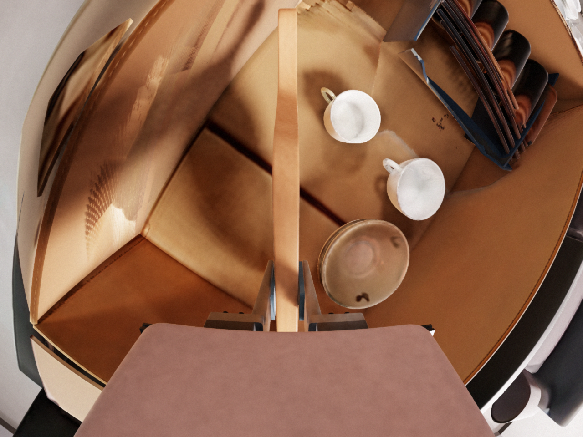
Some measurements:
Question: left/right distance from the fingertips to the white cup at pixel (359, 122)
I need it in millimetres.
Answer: 101 millimetres right.

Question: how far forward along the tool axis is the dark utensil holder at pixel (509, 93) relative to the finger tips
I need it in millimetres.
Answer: 106 millimetres.

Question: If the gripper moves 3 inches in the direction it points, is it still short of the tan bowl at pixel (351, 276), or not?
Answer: Yes.

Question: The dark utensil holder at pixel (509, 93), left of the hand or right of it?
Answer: Right.

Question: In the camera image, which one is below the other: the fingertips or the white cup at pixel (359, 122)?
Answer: The fingertips.

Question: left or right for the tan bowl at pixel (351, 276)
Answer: Right.

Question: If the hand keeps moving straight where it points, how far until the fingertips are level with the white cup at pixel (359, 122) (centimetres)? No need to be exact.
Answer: 20 centimetres.

